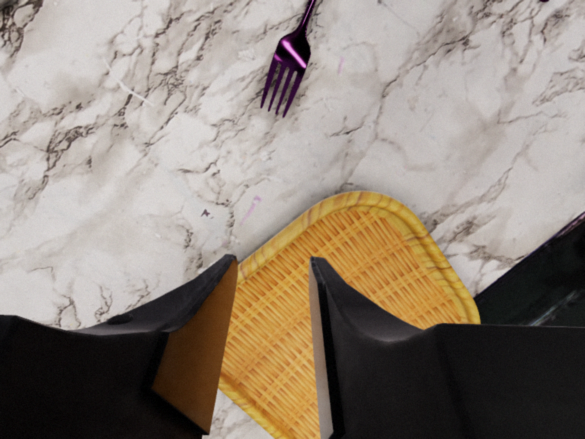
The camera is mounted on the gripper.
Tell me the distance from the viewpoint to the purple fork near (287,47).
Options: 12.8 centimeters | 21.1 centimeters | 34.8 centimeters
21.1 centimeters
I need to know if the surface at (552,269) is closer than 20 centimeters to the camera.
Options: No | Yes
No
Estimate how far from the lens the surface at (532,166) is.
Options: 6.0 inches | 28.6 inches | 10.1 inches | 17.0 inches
10.1 inches
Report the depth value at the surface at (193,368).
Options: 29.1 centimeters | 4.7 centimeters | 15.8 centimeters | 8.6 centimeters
8.6 centimeters
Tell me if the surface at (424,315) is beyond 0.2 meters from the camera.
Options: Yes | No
Yes
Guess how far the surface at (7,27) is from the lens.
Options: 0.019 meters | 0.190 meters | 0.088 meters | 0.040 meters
0.190 meters
